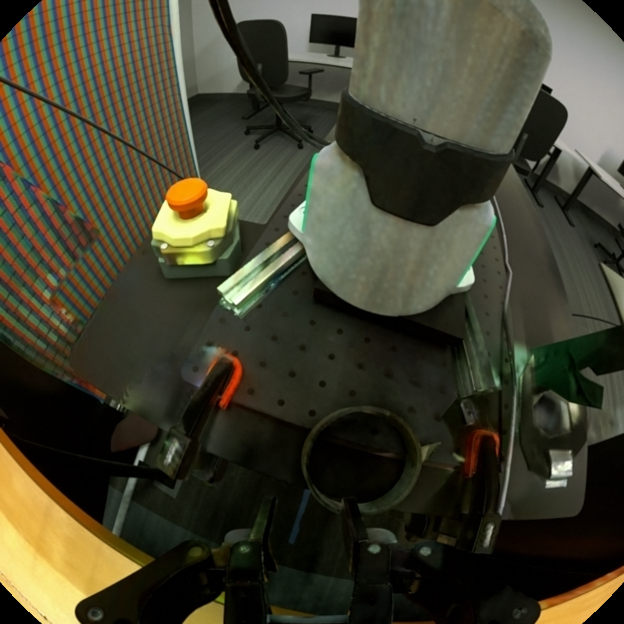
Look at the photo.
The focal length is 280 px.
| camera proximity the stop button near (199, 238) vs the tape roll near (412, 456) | tape roll |
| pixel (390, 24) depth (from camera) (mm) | 77 |
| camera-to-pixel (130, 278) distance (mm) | 278 |
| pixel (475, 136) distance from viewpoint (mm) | 103 |
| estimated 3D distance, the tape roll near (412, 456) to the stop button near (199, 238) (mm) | 254 |
